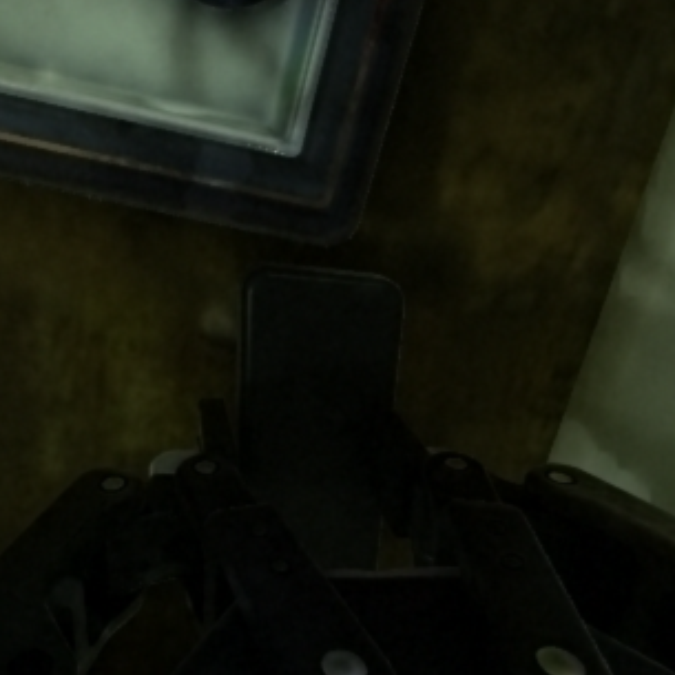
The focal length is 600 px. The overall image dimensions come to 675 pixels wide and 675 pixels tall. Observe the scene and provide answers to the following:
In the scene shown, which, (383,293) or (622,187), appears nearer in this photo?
(383,293)

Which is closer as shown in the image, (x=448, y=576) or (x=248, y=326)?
(x=448, y=576)

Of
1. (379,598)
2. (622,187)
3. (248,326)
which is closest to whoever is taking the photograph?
(379,598)

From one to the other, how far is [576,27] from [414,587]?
0.149 m

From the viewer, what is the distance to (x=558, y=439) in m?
0.215

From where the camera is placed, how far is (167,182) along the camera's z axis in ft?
0.437

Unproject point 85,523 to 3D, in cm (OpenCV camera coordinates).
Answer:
(-4.3, 3.2, 9.4)

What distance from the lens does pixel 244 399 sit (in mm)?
149

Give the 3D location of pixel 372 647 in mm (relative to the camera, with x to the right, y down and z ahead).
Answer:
(3, 37, 72)

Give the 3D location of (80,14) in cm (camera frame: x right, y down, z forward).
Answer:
(-6.3, -7.8, 13.7)

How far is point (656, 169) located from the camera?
19.5cm

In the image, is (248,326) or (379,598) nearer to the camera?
(379,598)

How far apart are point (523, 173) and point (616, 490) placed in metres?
0.091

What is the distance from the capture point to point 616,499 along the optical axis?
0.410ft

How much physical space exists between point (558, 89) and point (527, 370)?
0.079 m

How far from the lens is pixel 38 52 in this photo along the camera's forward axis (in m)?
0.137

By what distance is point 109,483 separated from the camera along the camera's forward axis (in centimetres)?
10.5

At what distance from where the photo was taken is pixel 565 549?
0.419 feet

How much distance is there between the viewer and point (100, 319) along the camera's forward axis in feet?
0.534

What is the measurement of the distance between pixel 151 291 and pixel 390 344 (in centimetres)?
6.8

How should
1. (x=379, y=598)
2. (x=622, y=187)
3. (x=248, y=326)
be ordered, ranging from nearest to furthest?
(x=379, y=598) → (x=248, y=326) → (x=622, y=187)

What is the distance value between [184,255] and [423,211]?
0.222ft

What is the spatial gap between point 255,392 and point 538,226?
0.096 meters
